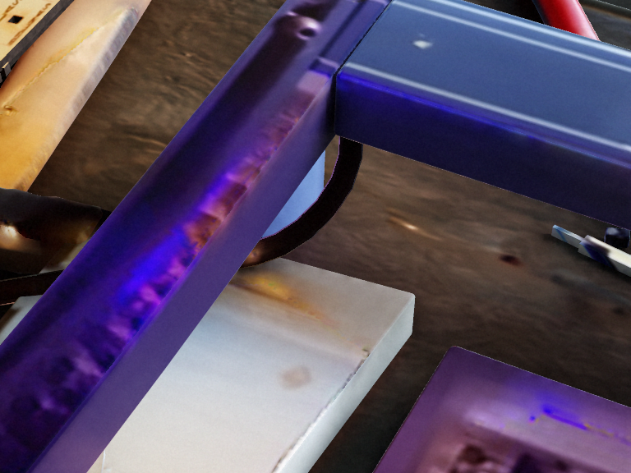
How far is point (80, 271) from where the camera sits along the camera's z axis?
0.413m

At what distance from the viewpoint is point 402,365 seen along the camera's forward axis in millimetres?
503

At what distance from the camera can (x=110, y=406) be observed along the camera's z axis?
0.400 meters

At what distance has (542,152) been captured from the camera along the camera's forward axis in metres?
0.450

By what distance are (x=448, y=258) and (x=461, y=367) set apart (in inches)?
2.49

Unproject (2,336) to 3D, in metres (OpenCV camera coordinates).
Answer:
(-0.076, 0.024, 0.485)

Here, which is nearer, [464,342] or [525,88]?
[525,88]

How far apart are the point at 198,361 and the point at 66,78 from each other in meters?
0.121

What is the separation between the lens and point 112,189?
1.800 feet

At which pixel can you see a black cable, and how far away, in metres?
(263, 254), 0.501 metres

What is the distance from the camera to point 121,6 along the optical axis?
1.942ft

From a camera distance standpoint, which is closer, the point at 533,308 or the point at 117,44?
the point at 533,308

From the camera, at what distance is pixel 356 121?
0.469 m

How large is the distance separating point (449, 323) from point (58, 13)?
6.15 inches

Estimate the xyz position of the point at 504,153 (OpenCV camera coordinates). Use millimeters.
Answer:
(43, -19, 455)

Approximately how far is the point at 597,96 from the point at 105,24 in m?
0.180

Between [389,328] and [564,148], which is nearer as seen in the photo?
[564,148]

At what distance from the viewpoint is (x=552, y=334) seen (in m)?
0.512
